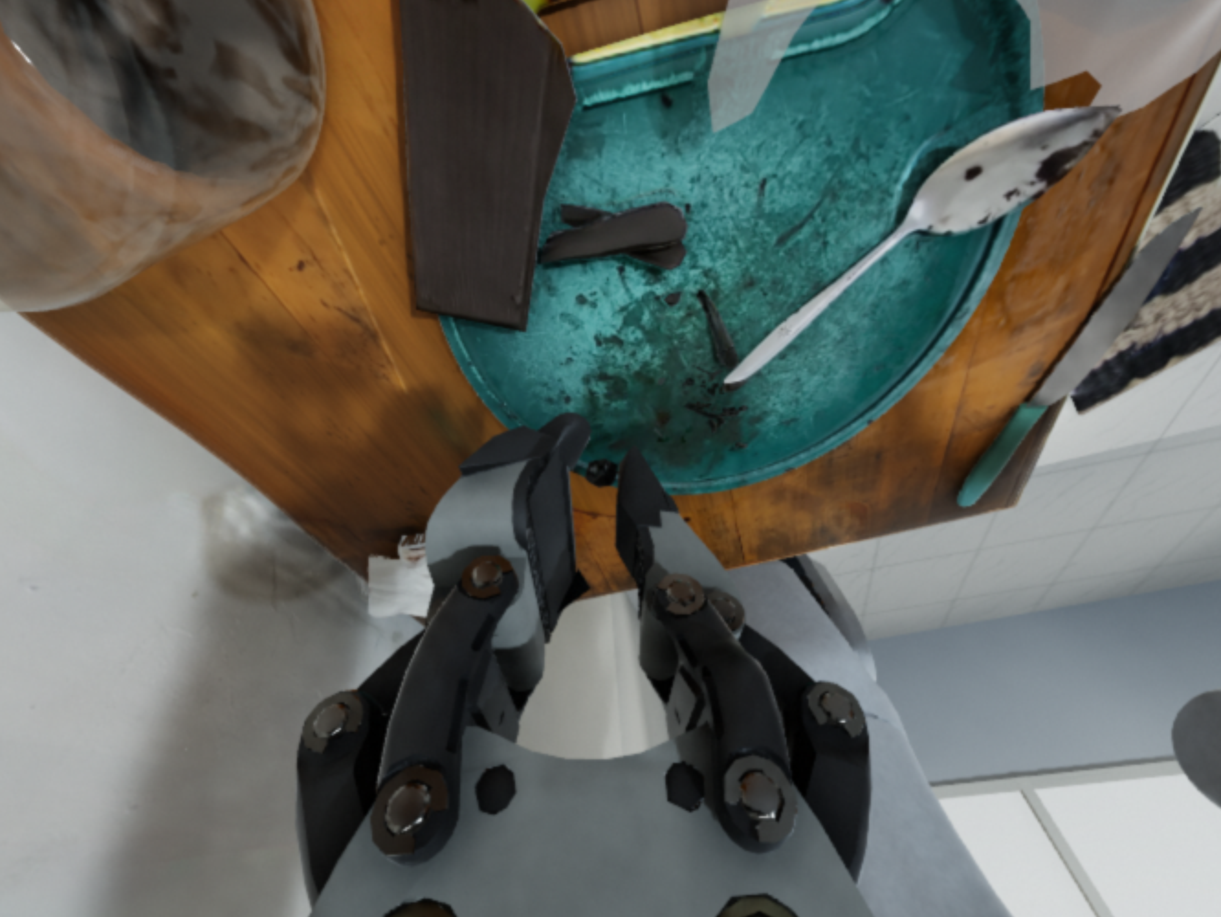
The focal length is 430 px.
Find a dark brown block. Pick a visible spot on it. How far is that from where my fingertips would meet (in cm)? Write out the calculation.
Where the fingertips would meet: at (601, 468), depth ≈ 13.1 cm
Dark brown block: at (473, 55), depth ≈ 16.1 cm
Forward = object depth − fingertip depth = 16.1 − 13.1 = 3.0 cm
Right of the fingertips ≈ -4.8 cm
Down from the fingertips ≈ -15.5 cm
Total distance = √(forward² + right² + down²) = √(3.0² + (-4.8)² + (-15.5)²) = 16.5 cm
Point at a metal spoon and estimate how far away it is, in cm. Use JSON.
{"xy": [965, 180], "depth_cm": 20.2}
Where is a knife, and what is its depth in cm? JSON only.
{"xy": [1060, 382], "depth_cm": 29.6}
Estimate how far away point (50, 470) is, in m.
0.27
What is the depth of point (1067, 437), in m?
1.38
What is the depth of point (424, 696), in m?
0.06
